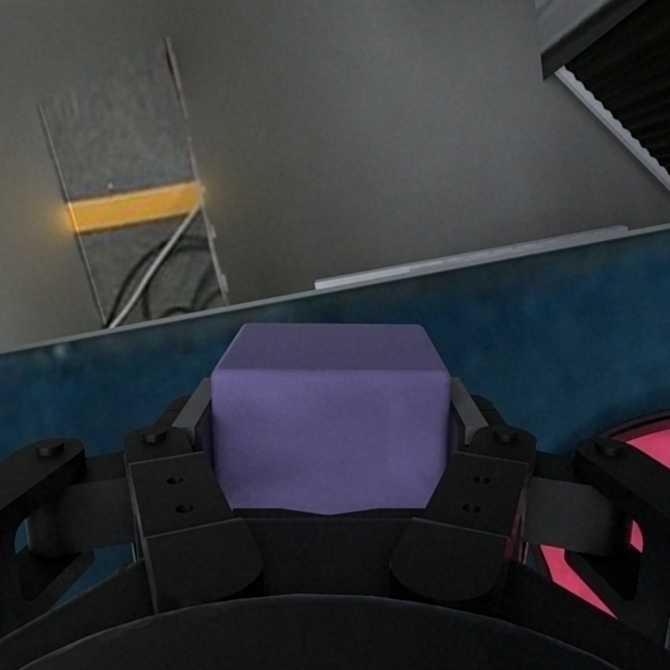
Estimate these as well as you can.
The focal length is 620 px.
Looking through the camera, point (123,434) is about 26.8 cm away.
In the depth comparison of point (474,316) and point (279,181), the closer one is point (474,316).
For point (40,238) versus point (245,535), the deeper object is point (40,238).
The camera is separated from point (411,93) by 90.5 cm.
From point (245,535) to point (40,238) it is 102.3 cm.
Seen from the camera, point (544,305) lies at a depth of 24.8 cm.
